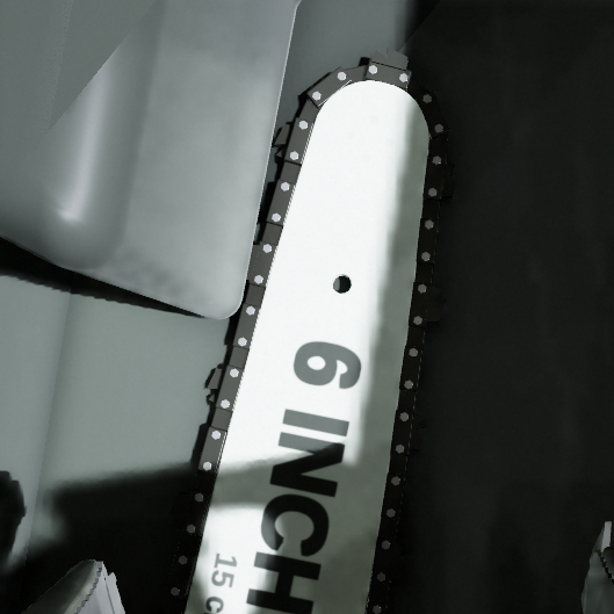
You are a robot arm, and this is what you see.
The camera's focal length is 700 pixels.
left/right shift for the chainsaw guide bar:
left by 0.01 m
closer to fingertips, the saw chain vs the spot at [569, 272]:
the saw chain
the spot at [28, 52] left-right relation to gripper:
left
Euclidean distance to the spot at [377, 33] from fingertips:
0.11 m
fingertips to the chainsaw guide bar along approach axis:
0.05 m
